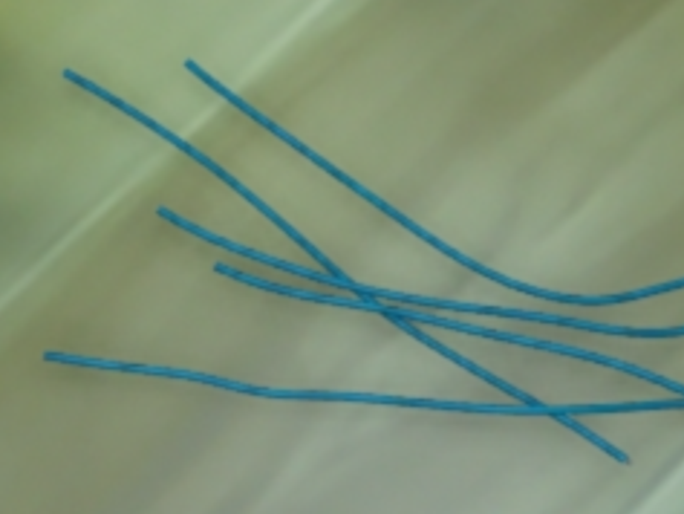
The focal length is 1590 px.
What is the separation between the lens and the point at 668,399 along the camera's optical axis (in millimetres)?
372

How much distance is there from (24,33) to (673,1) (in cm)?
16.2

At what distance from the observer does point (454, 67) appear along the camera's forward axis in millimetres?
399

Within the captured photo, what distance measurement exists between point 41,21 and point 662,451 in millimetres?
185

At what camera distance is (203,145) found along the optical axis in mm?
392

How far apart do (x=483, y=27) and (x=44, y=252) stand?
0.401 feet

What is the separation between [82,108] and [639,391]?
0.497 feet

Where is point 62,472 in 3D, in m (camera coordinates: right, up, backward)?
(-0.065, -0.050, -0.366)

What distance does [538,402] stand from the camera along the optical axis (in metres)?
0.37

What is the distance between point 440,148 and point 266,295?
5.6cm

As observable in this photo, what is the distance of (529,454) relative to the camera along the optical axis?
14.53 inches

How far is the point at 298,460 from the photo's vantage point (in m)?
0.37

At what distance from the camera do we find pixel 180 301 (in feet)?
1.25

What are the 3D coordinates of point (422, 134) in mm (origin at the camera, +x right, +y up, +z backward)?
(20, 30, -394)

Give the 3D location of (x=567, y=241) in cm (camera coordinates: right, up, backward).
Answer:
(5.4, 0.4, -38.5)

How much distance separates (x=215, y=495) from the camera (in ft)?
1.20

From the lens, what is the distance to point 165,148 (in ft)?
1.29

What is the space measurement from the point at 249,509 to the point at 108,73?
0.380 ft
